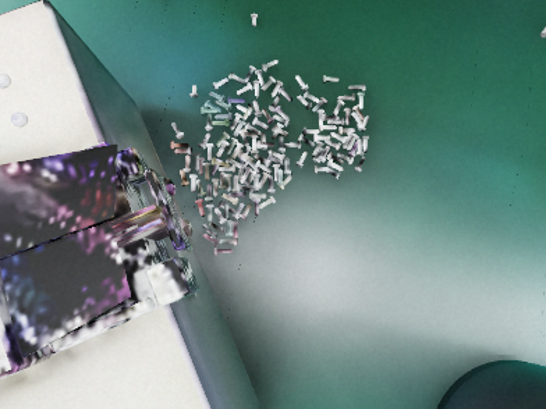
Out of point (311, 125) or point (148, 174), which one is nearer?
point (148, 174)

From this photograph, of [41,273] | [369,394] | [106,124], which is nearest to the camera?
[41,273]

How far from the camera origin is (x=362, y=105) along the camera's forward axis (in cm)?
21.0

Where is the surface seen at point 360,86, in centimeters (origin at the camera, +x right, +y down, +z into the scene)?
(3.7, -5.0, 21.0)

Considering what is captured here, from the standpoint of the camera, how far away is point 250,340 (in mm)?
200

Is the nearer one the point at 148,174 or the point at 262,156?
the point at 148,174

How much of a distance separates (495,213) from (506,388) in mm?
74

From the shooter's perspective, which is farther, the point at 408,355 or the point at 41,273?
the point at 408,355

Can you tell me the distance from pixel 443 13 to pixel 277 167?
102 millimetres

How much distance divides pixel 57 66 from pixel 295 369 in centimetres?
13.7

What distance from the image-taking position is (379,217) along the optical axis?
0.206m

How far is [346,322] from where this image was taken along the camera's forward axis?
201 mm

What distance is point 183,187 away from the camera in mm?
208

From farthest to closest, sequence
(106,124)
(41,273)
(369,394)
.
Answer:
(369,394) > (106,124) > (41,273)

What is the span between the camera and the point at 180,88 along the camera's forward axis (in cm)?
21.3

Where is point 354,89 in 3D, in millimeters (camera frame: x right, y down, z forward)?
(35, -49, 211)

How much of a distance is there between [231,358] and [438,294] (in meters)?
0.086

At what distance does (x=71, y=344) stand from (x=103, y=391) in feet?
0.044

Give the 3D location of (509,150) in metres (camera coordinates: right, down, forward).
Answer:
(0.101, -0.023, 0.209)

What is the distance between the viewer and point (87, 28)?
0.711 ft

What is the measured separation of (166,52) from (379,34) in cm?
9.2

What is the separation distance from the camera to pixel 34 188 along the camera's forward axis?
0.360 feet

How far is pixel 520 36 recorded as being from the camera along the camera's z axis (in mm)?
215
